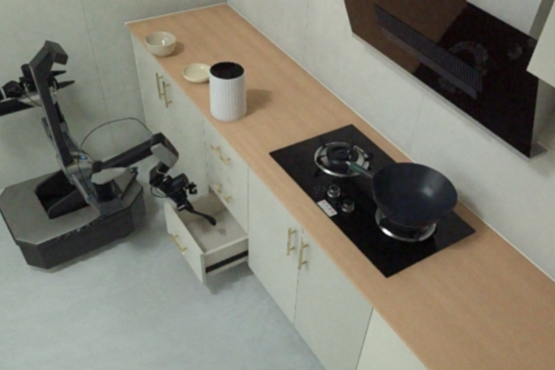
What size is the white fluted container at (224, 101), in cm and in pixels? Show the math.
Physical size ≈ 24.3 cm
Opposite edges: (226, 61), (228, 121)
Size in pixels = sqrt((228 - 226)^2 + (121 - 61)^2) = 60 px
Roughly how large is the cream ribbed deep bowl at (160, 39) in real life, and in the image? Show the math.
Physical size ≈ 13.6 cm
Opposite edges: (145, 43), (175, 43)
Size in pixels = 175 - 145 = 30 px
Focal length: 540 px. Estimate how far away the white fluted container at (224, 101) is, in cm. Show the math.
Depth = focal length * physical size / size in pixels = 540 * 24.3 / 60 = 218.7 cm
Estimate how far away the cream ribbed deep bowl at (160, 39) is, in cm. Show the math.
Depth = focal length * physical size / size in pixels = 540 * 13.6 / 30 = 244.8 cm
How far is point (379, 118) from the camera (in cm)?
229.1
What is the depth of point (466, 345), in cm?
161.4
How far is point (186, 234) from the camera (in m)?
2.465
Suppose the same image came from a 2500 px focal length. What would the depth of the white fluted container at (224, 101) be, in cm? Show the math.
Depth = focal length * physical size / size in pixels = 2500 * 24.3 / 60 = 1012.5 cm
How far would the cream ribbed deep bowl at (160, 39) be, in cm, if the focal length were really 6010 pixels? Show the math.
Depth = focal length * physical size / size in pixels = 6010 * 13.6 / 30 = 2724.5 cm
